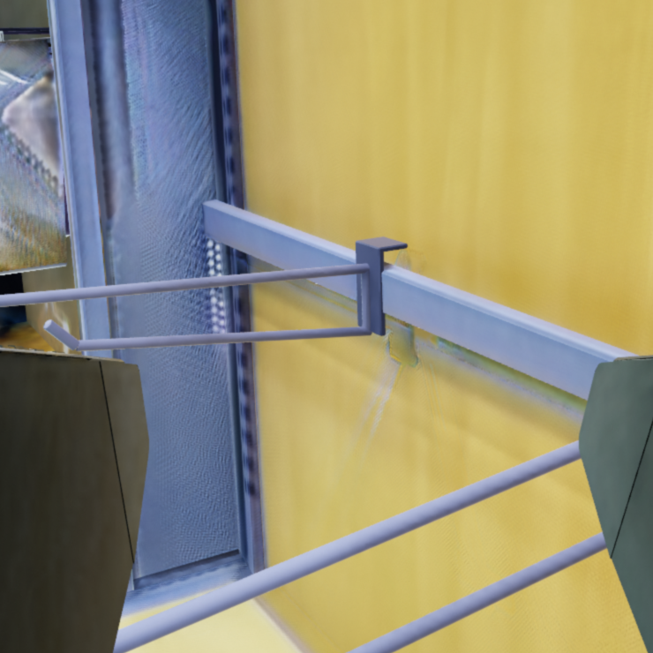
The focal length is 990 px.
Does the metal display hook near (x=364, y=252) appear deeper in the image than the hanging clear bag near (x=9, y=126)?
no
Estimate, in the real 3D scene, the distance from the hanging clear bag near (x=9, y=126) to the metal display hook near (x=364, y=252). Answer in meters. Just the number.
0.393
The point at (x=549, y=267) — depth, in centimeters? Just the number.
51.2
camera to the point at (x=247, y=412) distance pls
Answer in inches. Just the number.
35.1
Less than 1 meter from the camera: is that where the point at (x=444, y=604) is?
yes
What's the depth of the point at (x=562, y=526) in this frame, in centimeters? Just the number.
54.0
